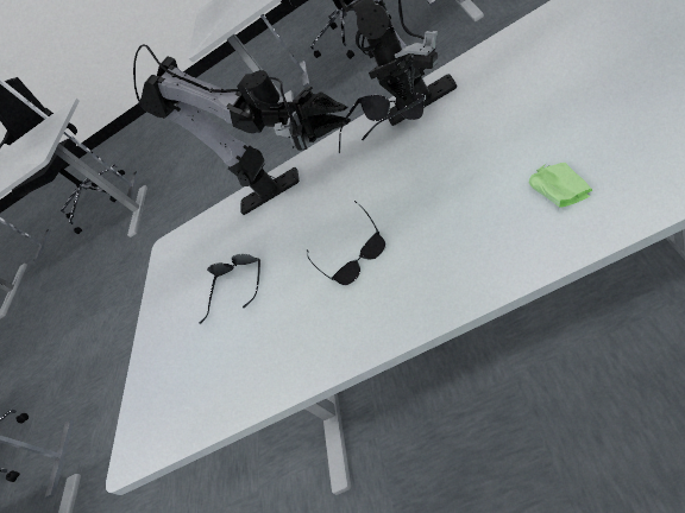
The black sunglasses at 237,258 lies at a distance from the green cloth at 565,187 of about 31.3 inches.
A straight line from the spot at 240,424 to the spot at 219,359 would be 7.7 inches long.
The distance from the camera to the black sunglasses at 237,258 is 50.3 inches.
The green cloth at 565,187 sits 34.6 inches from the camera.
